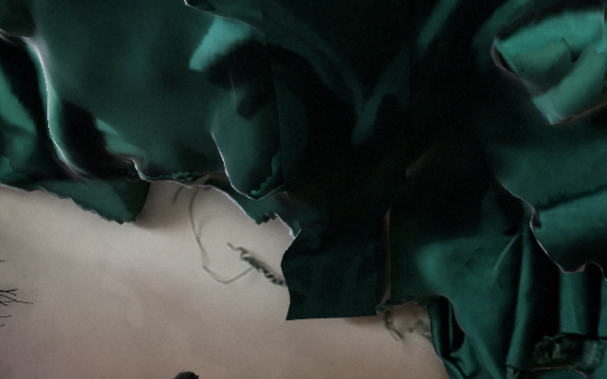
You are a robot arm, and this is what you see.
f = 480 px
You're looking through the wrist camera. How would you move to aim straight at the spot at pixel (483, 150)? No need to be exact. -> Right: 2in; up: 1in.
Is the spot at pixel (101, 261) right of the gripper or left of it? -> Left.
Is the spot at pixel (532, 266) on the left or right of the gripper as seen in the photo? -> Right.
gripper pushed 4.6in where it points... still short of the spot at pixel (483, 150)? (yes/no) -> No.
